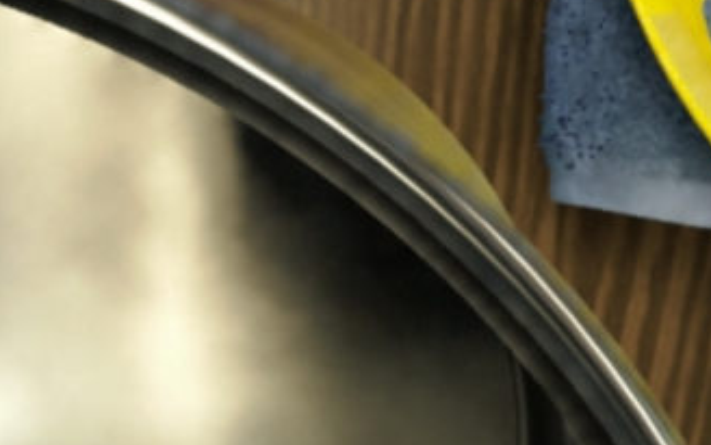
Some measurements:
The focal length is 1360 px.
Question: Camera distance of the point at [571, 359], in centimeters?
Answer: 5.1 centimeters

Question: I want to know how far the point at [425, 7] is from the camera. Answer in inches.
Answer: 9.5 inches

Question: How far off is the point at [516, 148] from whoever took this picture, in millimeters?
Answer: 244 millimeters

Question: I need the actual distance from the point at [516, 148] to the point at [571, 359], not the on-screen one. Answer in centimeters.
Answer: 19.5 centimeters

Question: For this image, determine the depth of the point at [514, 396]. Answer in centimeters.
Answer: 12.3 centimeters

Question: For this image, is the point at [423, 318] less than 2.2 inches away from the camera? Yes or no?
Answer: no

